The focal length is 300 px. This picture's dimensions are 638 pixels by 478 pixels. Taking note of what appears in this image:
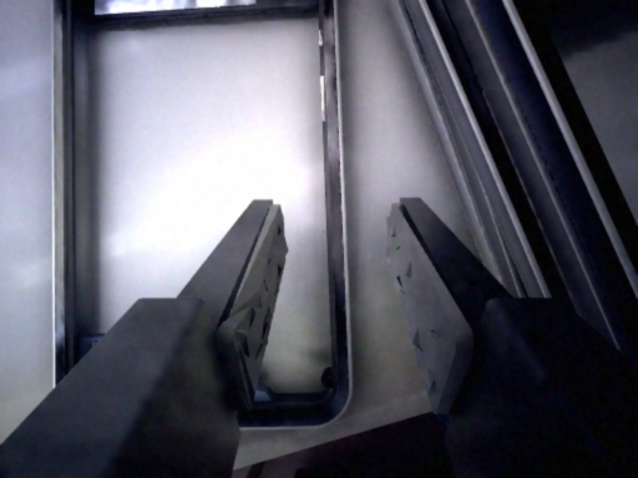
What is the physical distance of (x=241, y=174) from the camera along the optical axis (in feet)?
0.298

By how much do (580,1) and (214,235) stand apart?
0.129 meters

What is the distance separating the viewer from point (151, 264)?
90mm

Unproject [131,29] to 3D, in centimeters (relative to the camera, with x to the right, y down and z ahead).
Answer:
(-5.9, -6.6, 9.5)

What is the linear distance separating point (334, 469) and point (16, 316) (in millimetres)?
939

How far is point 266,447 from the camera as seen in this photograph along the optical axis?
8.6 centimetres

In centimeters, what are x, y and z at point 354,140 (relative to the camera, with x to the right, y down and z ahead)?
(1.1, -3.0, 9.0)

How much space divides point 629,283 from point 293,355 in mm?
74

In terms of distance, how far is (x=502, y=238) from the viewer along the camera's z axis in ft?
0.234

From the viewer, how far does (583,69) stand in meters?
0.089

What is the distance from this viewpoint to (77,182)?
0.086 meters

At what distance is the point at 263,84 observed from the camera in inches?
3.63

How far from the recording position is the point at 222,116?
92mm

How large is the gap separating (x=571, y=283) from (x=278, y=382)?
0.075m

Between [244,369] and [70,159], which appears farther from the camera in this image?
[70,159]

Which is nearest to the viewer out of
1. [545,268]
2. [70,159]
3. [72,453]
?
[72,453]

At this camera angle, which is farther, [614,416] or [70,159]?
[70,159]

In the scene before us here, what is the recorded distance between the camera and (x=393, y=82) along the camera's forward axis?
9.1 centimetres

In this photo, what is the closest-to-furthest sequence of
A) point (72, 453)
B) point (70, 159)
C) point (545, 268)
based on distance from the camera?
point (72, 453) < point (545, 268) < point (70, 159)

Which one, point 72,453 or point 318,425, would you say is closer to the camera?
point 72,453

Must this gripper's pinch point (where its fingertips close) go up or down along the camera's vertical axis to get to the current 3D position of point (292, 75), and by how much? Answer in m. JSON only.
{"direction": "up", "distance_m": 0.048}

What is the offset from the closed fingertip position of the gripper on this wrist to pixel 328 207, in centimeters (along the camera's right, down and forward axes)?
(-0.1, -0.7, 1.1)

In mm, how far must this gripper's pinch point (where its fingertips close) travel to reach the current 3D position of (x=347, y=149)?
32

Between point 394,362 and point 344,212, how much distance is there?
0.149ft

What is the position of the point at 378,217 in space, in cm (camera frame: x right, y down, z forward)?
(1.7, -0.6, 8.9)

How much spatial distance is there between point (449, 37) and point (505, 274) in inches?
2.19

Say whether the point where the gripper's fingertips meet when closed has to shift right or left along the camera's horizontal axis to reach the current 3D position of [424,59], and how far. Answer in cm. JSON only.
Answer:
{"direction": "right", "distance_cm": 2.4}
